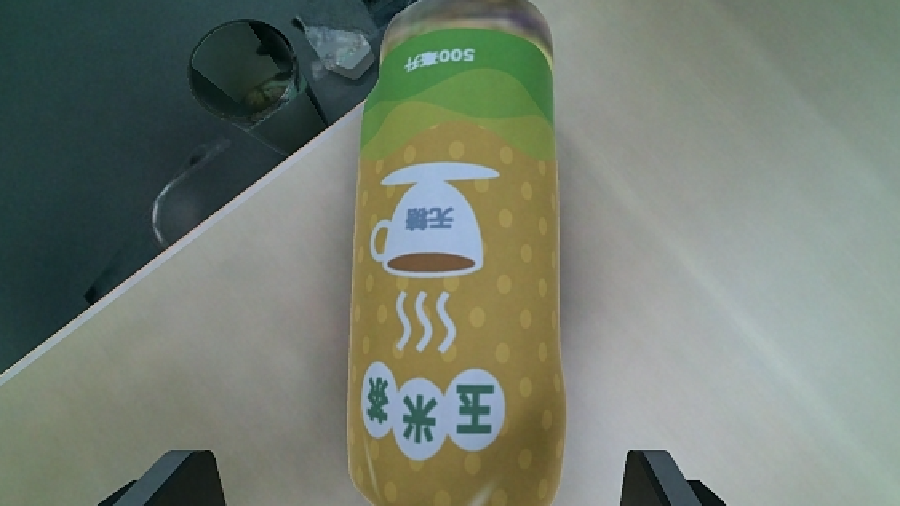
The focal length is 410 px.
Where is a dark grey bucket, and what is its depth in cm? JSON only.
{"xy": [250, 90], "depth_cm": 80.6}
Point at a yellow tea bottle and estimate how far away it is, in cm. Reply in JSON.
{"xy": [440, 332], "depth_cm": 10.6}
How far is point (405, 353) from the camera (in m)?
0.108
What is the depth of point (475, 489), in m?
0.101
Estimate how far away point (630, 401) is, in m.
0.164
